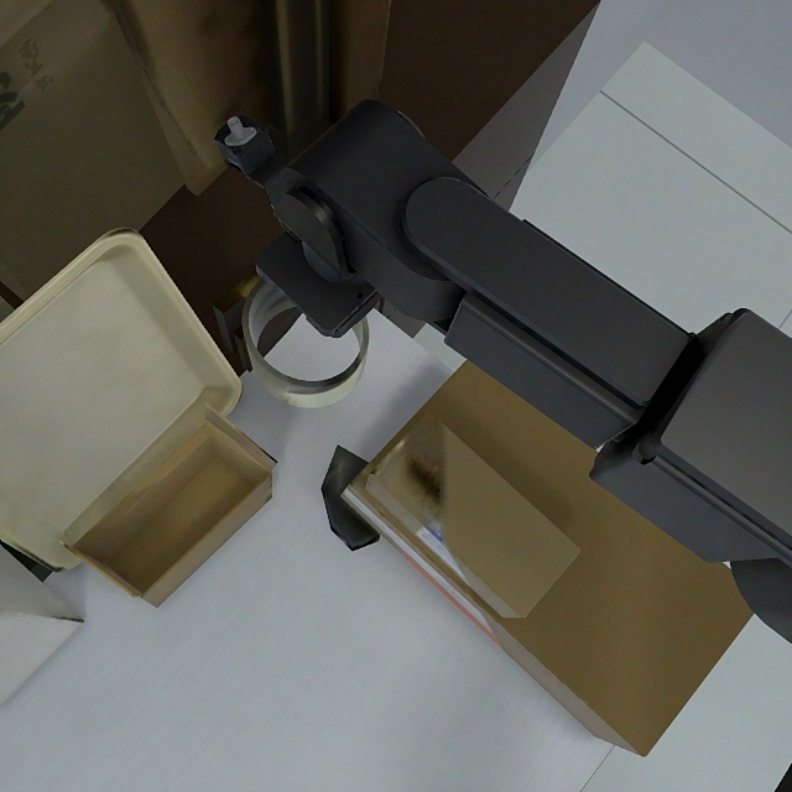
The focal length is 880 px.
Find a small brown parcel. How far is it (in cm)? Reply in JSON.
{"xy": [477, 540], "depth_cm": 67.6}
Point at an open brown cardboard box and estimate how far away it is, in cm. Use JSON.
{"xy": [157, 563], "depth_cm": 84.0}
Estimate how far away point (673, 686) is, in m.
0.734
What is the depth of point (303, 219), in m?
0.453
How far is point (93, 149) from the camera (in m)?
0.792
